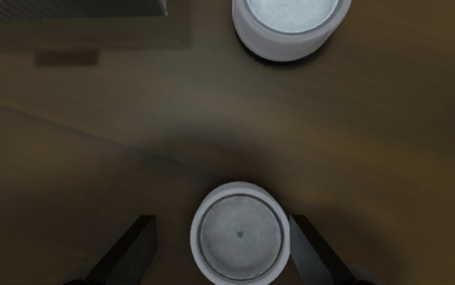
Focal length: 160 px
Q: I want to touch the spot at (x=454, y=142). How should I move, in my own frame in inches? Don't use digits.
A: six inches right; two inches up; one inch forward
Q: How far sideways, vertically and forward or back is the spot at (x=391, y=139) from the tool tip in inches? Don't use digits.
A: five inches right; two inches up; one inch forward
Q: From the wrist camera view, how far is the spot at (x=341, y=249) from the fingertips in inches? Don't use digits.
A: three inches
